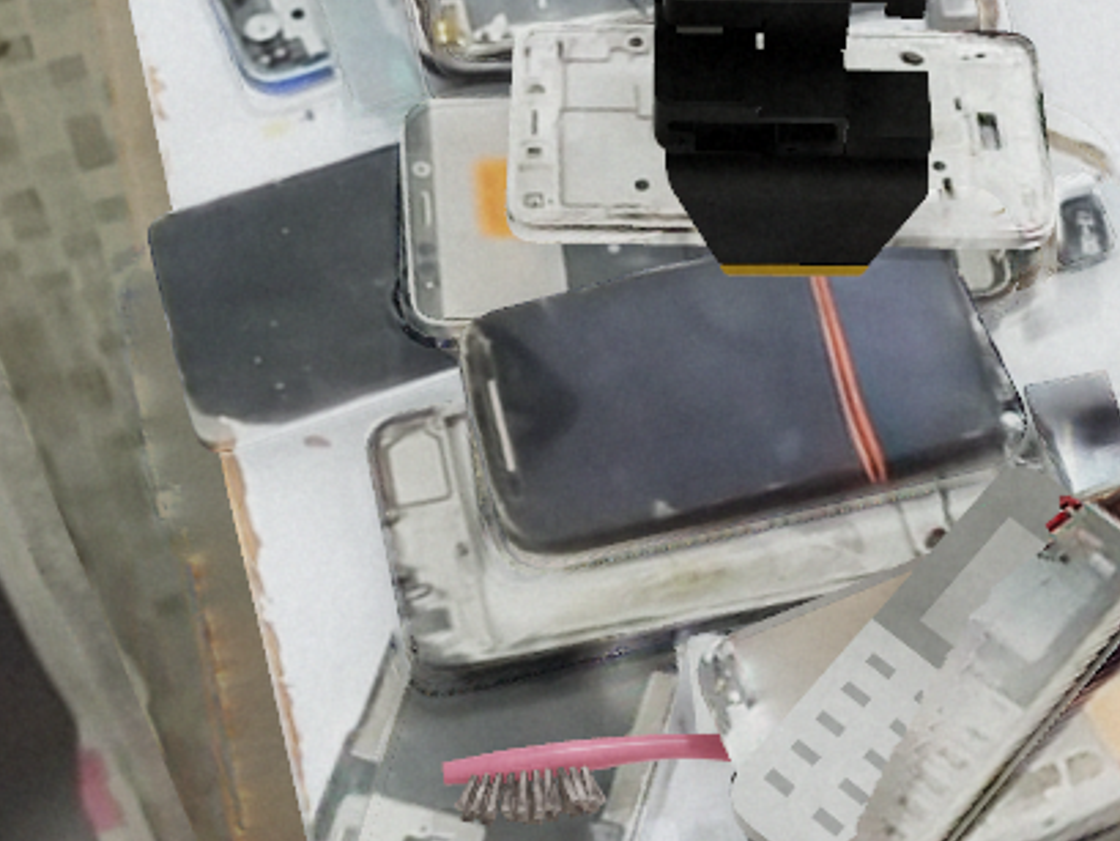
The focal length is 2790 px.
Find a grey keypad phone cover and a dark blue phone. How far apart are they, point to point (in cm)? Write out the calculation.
Grey keypad phone cover: at (948, 721), depth ≈ 63.1 cm
Dark blue phone: at (642, 456), depth ≈ 68.9 cm
Gap in the image plane ≈ 9.1 cm
Depth gap = 68.9 - 63.1 = 5.8 cm
Distance = √(gap in the image plane² + depth gap²) = √(9.1² + 5.8²) = 10.8 cm
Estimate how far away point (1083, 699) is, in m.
0.645
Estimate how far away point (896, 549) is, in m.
0.697
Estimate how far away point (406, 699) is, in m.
0.672
